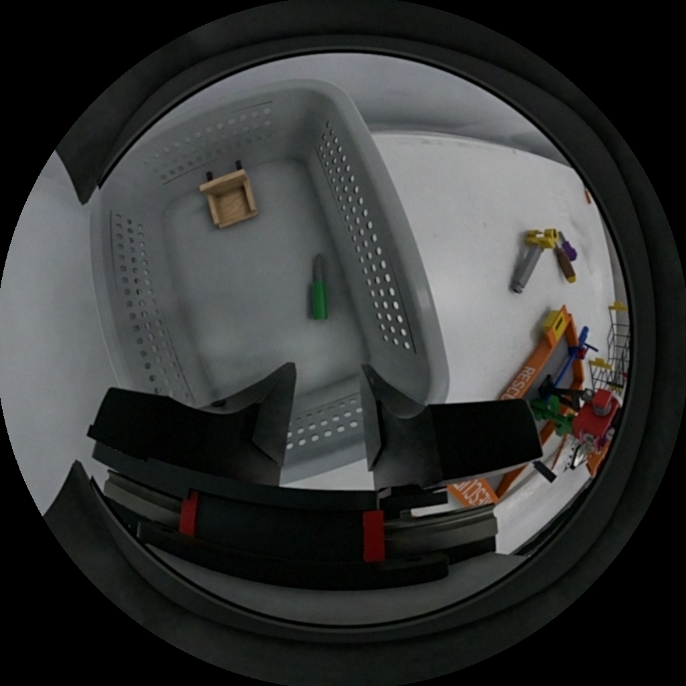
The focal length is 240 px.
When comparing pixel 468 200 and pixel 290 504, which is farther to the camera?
pixel 468 200

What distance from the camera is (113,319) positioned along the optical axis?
0.428 ft

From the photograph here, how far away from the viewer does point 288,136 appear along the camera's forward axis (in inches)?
7.45

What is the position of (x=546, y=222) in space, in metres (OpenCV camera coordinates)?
(0.399, -0.236, 0.306)

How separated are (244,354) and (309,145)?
9.79 inches

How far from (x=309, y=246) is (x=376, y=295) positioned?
0.322 feet

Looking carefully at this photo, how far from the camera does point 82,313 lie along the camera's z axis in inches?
7.03

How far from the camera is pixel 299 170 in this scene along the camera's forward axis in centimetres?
23.2

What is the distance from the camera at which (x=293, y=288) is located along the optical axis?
0.824 feet

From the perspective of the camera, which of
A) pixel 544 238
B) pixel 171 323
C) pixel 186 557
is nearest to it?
pixel 186 557

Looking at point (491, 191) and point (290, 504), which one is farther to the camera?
point (491, 191)

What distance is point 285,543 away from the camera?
0.024m

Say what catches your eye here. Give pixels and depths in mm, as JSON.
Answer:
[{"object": "cage", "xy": [596, 363], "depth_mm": 354}, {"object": "seat", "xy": [226, 199], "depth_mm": 209}]

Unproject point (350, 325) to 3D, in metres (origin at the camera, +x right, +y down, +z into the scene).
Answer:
(0.009, -0.019, 0.267)

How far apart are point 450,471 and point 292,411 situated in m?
0.226

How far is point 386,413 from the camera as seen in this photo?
0.249ft

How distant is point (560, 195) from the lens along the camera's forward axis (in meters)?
0.310

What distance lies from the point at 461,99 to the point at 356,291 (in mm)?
404
